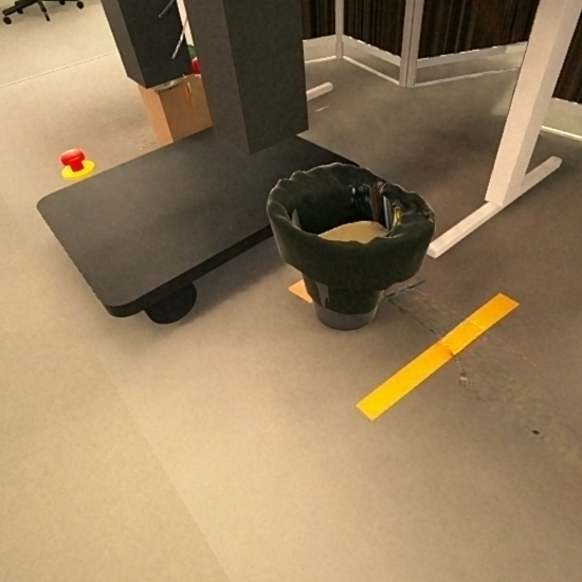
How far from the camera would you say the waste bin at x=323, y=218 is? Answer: 0.825 m
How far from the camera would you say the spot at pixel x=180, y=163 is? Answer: 1.198 m
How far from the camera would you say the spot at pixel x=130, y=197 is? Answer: 1.096 m
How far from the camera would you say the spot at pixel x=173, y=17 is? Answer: 1.029 m
